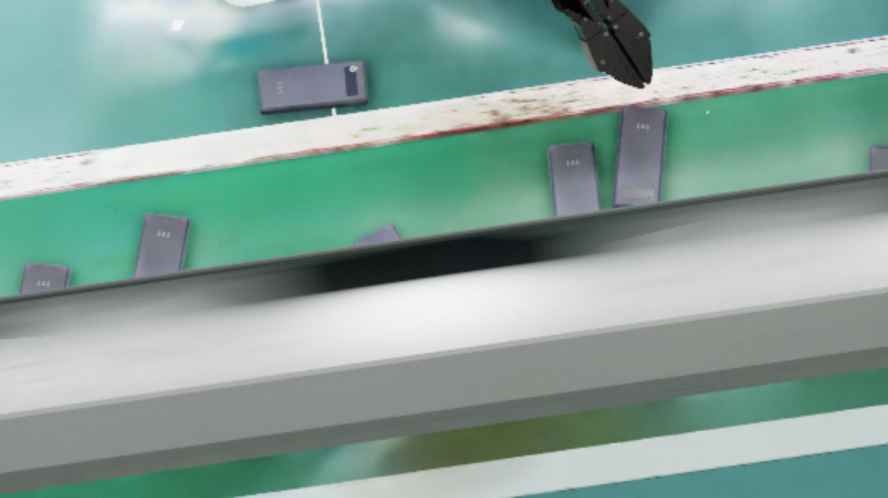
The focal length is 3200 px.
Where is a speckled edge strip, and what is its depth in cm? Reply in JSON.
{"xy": [376, 122], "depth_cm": 332.0}
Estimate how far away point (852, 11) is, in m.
3.332
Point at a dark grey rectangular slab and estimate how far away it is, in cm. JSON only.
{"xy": [341, 87], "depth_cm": 332.8}
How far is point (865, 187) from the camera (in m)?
2.241
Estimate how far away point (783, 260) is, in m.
2.360
